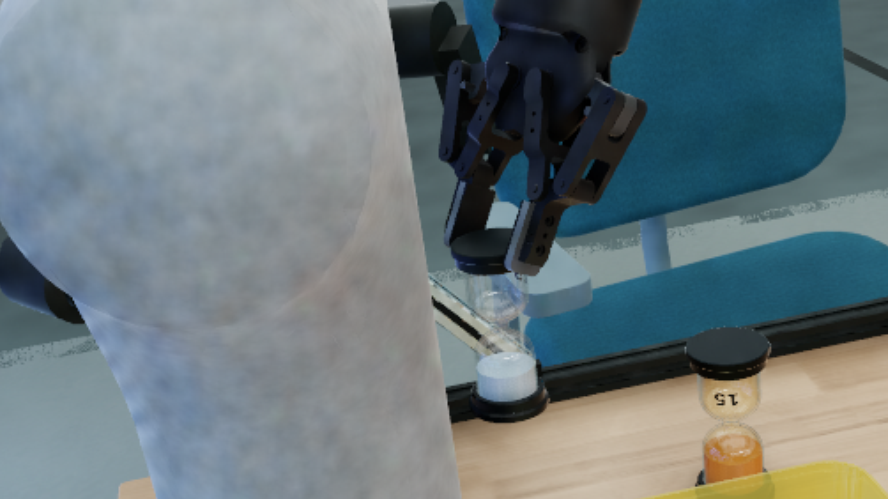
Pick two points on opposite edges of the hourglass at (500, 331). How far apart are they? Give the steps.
True size: about 11.0 cm
Opposite edges: (488, 228), (511, 422)
Apparent size = sqrt((511 - 488)^2 + (422 - 228)^2) = 195 px
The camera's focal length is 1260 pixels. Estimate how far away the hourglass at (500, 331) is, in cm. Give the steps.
Depth = focal length * true size / apparent size = 1260 * 11.0 / 195 = 71.1 cm
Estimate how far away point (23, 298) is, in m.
0.856
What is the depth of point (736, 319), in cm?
144.4
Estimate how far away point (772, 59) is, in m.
1.514
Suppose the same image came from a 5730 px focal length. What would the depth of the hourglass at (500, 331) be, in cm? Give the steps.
Depth = focal length * true size / apparent size = 5730 * 11.0 / 195 = 323.2 cm
